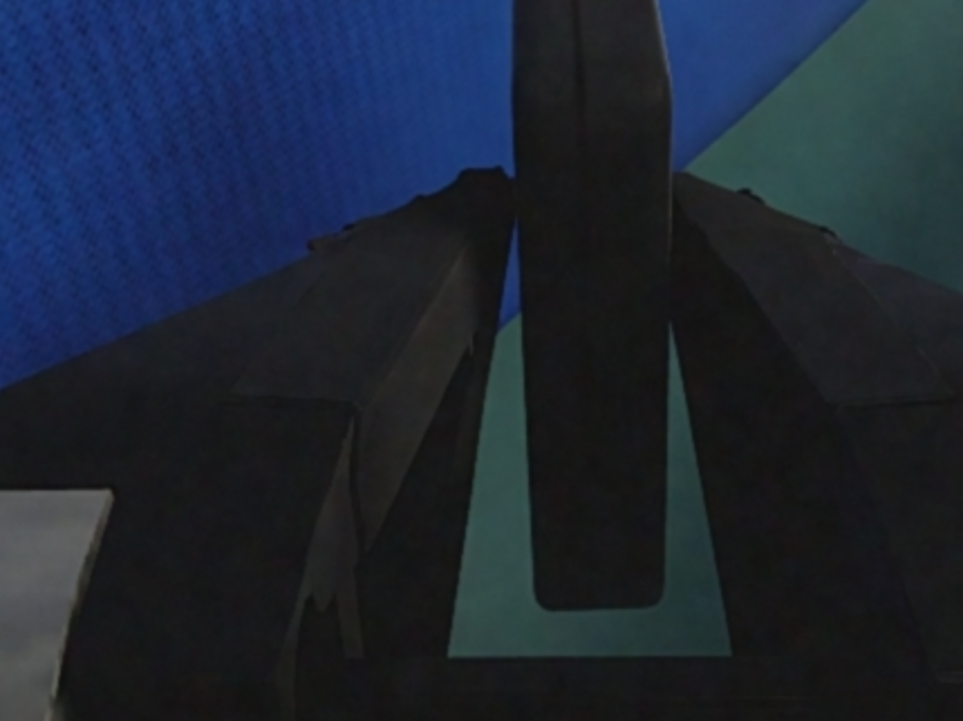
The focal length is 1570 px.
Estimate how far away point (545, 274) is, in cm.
14.3
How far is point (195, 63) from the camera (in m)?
0.231
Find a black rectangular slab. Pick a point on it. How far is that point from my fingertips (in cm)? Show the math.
Where the fingertips would meet: at (583, 214), depth: about 16.6 cm
Black rectangular slab: at (583, 14), depth: about 14.4 cm
Forward = object depth - fingertip depth = 14.4 - 16.6 = -2.2 cm
Right of the fingertips: about 0.0 cm
Down from the fingertips: about -1.9 cm
Straight-line distance = sqrt(forward^2 + right^2 + down^2) = sqrt((-2.2)^2 + 0.0^2 + (-1.9)^2) = 2.9 cm
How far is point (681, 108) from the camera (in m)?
0.405
